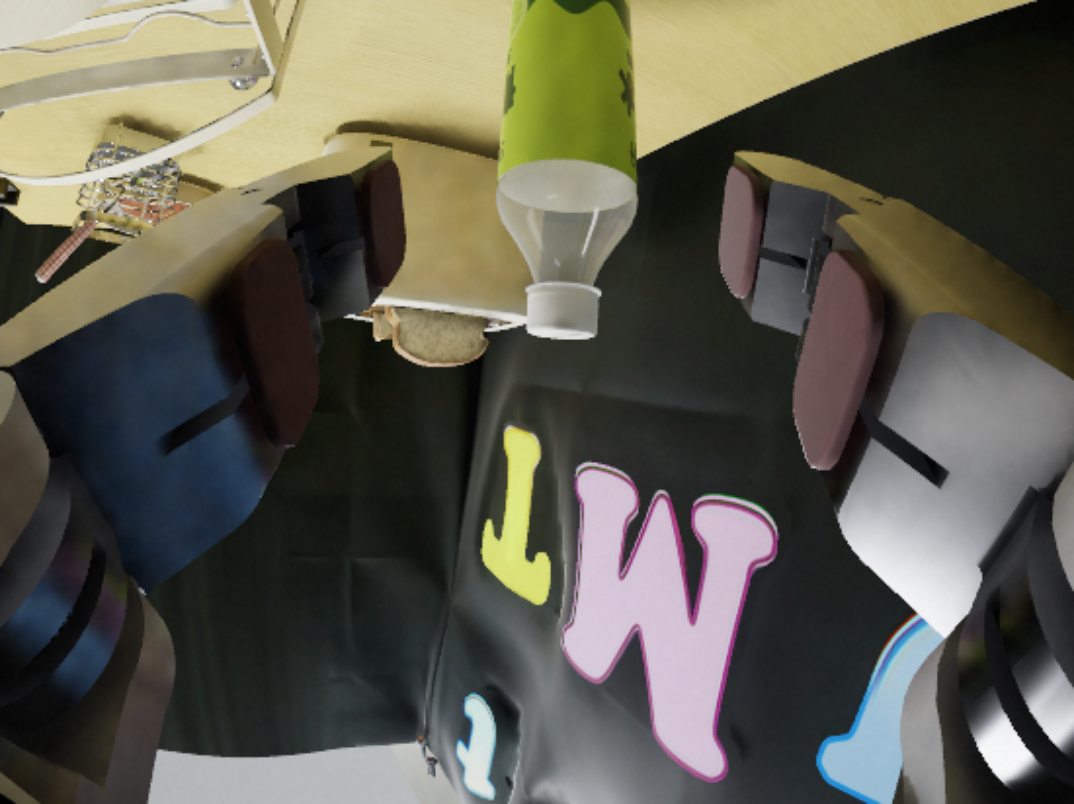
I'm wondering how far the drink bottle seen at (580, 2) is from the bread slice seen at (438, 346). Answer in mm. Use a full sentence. The real-world distance between the bread slice seen at (438, 346) and the drink bottle seen at (580, 2) is approximately 332mm.
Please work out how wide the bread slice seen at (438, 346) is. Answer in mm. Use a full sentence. A gripper closing on the bread slice seen at (438, 346) needs an opening of about 51mm.
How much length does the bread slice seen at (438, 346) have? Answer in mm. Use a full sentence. The overall length of the bread slice seen at (438, 346) works out to 88mm.
